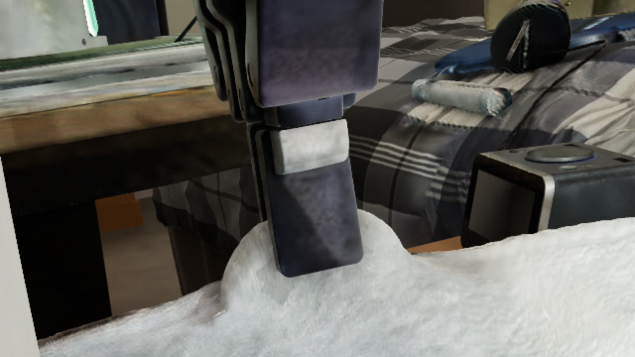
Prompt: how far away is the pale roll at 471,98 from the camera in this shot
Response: Roughly 1192 millimetres from the viewpoint.

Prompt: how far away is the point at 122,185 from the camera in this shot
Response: Roughly 892 millimetres from the viewpoint.

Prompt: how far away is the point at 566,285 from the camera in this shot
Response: Roughly 268 millimetres from the viewpoint.

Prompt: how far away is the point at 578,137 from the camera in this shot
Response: Roughly 1006 millimetres from the viewpoint.

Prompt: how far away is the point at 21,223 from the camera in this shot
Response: Roughly 859 millimetres from the viewpoint.

